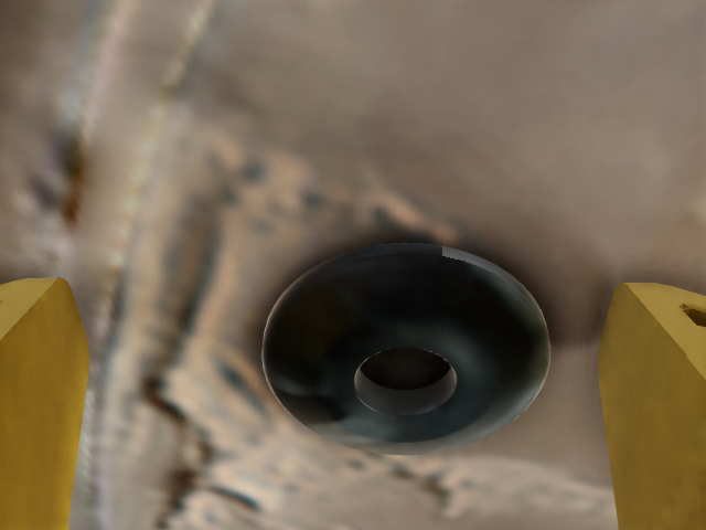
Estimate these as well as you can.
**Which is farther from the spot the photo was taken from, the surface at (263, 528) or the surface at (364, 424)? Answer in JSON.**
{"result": "surface at (263, 528)"}

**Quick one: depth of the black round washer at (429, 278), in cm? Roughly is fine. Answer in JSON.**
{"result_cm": 9}

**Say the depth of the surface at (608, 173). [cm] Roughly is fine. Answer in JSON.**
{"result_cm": 9}

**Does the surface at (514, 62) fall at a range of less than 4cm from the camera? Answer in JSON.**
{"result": false}

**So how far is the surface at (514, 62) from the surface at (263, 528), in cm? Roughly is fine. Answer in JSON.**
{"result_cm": 9}

